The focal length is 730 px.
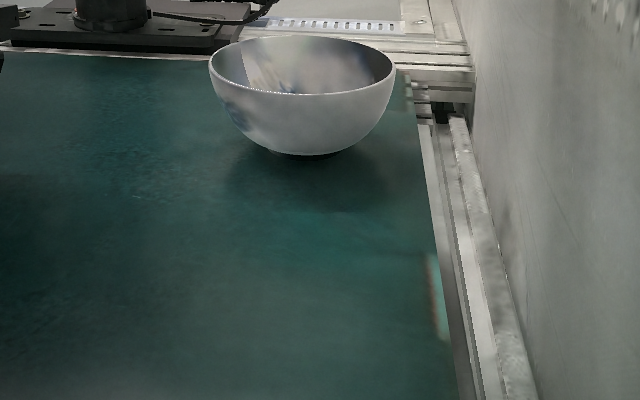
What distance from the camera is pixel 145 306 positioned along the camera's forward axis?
0.34 m

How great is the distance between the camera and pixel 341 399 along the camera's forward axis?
292 mm

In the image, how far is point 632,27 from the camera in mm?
256

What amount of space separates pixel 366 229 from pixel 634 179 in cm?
17.8

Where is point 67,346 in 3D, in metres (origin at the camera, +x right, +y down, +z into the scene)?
(-0.110, 0.064, 0.316)

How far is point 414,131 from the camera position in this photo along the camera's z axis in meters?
0.52

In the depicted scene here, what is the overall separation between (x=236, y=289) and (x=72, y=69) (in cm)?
34.3

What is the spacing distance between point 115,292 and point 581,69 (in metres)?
0.24

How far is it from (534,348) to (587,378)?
90mm

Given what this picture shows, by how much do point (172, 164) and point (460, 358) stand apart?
8.99 inches

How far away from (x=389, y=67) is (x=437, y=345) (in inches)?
8.42

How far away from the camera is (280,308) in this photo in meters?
0.34

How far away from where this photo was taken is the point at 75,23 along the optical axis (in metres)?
0.66

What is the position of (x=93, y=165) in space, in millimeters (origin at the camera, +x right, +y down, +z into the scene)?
(-144, -22, 462)

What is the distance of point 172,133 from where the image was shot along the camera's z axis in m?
0.51

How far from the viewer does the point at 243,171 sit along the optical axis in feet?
1.51

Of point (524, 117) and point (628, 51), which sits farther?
point (524, 117)

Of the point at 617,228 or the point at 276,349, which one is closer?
the point at 617,228

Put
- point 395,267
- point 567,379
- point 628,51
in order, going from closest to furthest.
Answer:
point 628,51 → point 567,379 → point 395,267

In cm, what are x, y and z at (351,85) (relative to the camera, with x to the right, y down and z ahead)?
(2.2, -8.0, 51.1)

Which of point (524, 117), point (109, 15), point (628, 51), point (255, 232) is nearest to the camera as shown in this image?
point (628, 51)

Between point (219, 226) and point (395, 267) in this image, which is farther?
point (219, 226)

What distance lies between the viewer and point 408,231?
1.321 ft
